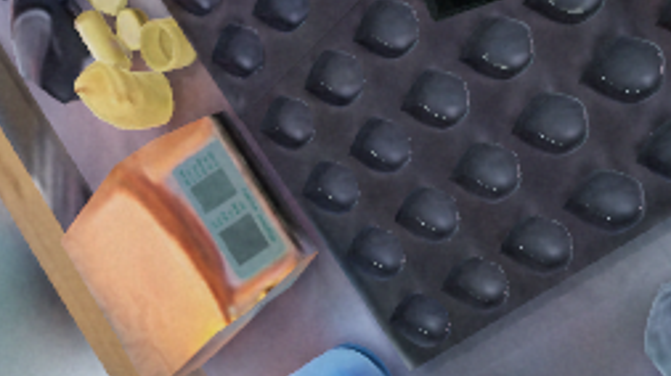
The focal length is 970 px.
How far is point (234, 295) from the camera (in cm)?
125.4
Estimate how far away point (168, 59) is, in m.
1.307
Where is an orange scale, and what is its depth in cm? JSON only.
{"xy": [147, 258], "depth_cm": 129.4}
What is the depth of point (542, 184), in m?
1.030
